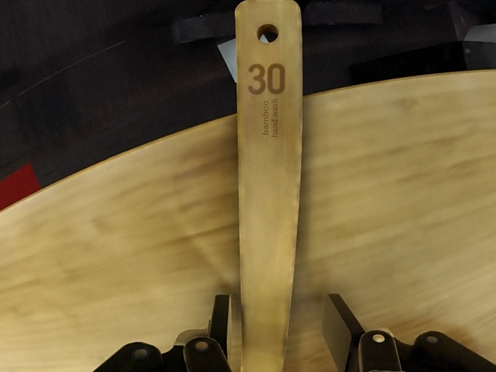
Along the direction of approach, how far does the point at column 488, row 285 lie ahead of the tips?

0.008 metres

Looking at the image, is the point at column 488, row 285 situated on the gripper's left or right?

Right

